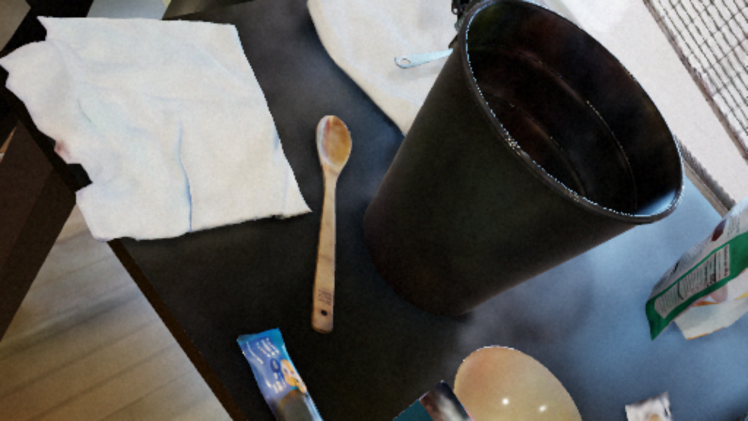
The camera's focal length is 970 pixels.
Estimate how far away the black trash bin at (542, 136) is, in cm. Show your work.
True span ≈ 32.2 cm
Edge pixels: (366, 208), (636, 79)
Span in pixels = √((636 - 366)² + (208 - 79)²) = 299 px
Distance from the camera = focal length × true span / span in pixels = 970 × 32.2 / 299 = 104.5 cm
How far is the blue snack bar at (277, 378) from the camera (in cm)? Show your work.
True span ≈ 4.1 cm
Edge pixels: (258, 388), (296, 370)
Span in pixels = √((296 - 258)² + (388 - 370)²) = 42 px
Distance from the camera = focal length × true span / span in pixels = 970 × 4.1 / 42 = 94.7 cm
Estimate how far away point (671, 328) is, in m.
1.285
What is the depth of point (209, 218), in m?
0.944
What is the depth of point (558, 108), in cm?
108.1
